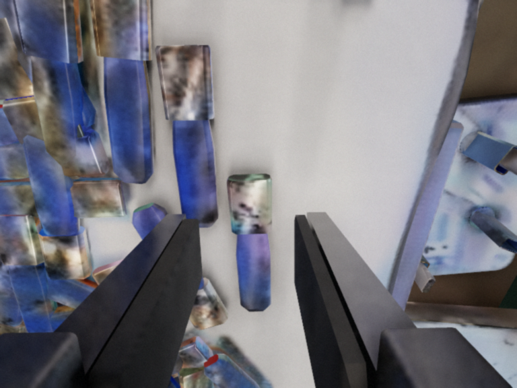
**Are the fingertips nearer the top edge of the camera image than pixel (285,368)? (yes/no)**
Yes.

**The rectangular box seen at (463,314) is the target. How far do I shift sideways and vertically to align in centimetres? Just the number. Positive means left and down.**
(-19.9, 16.5)

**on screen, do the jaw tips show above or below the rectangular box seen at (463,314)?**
Above.

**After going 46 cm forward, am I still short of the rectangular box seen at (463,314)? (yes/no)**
No.

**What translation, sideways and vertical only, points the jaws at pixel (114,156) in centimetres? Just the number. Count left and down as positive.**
(3.7, -1.6)

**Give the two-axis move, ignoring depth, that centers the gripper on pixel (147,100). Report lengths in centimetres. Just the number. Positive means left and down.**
(2.6, -3.1)

